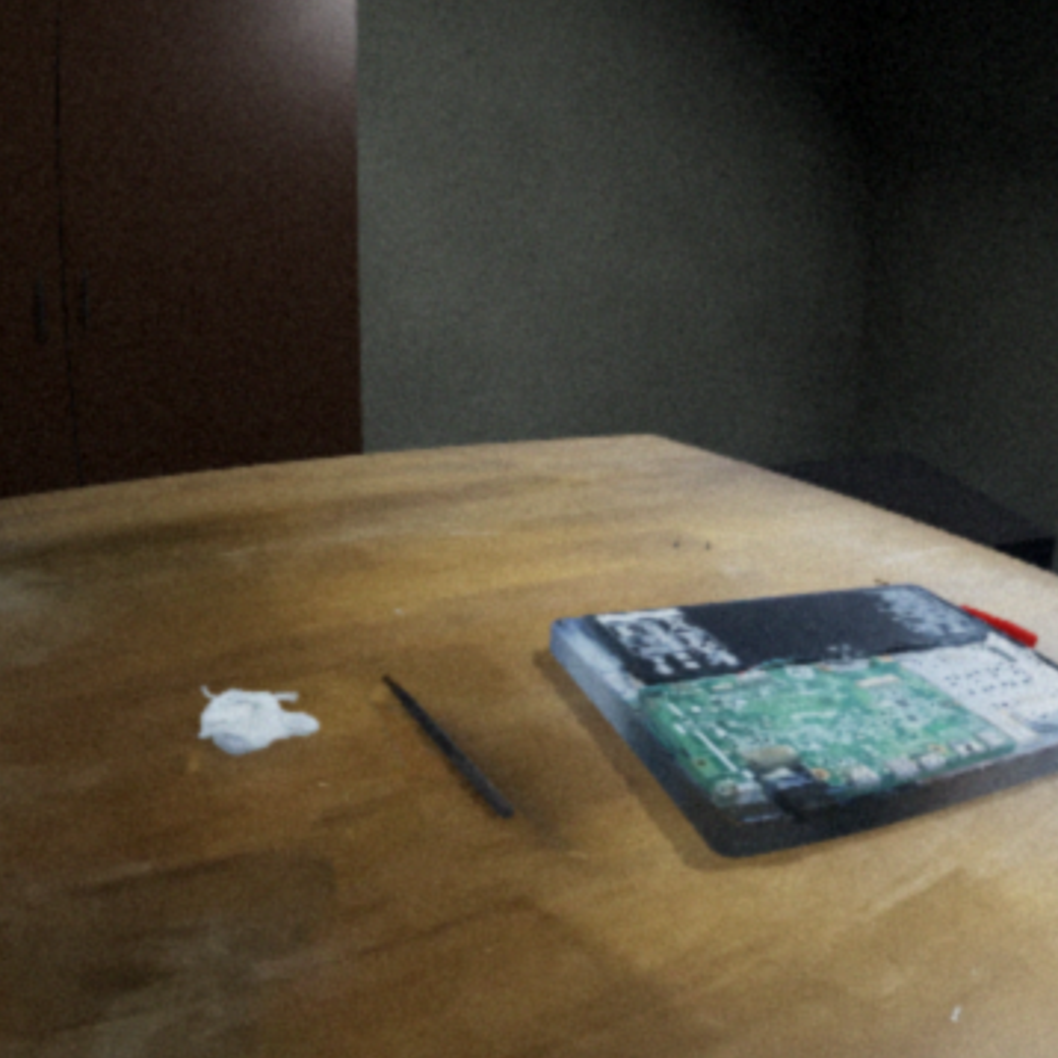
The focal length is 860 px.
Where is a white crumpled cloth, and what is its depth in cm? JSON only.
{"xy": [252, 713], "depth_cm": 41.8}
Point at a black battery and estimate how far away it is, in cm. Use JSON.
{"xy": [663, 660], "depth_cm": 44.2}
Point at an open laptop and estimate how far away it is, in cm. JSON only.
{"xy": [891, 769], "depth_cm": 33.4}
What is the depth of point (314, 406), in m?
2.035
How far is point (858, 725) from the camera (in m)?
0.372
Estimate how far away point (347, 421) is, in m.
2.080
